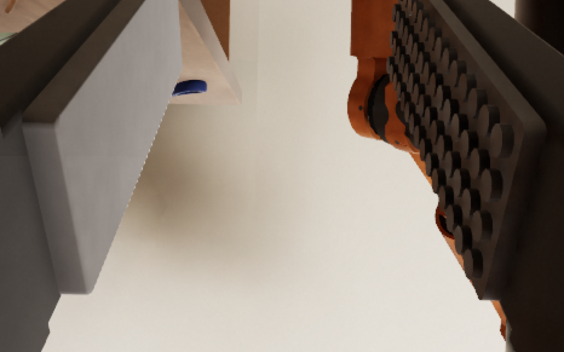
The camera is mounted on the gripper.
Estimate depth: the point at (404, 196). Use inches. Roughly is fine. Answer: About 41 inches from the camera.
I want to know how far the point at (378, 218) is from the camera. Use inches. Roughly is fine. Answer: Roughly 41 inches.
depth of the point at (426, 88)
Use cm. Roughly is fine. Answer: Estimated at 9 centimetres.
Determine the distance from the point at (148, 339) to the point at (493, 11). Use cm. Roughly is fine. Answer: approx 105 centimetres
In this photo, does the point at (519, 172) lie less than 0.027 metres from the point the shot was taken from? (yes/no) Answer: no
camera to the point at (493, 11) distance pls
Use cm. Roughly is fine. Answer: 8 centimetres.
